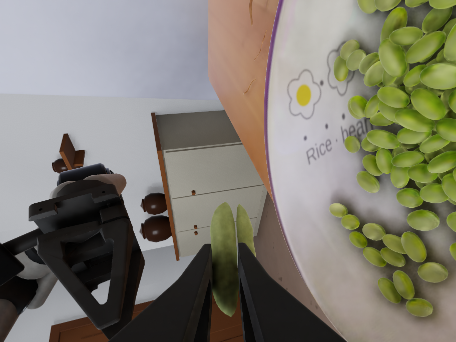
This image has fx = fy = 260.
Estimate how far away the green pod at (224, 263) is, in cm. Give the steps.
True span ≈ 5.2 cm
Endpoints: (222, 203), (226, 314)
Span in the image = √((226 − 222)² + (314 − 203)²) = 111 px
Distance from the camera = focal length × true span ÷ span in the image = 260 × 5.2 ÷ 111 = 12.2 cm
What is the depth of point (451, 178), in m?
0.092
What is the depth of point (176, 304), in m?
0.065
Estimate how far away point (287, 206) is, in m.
0.188
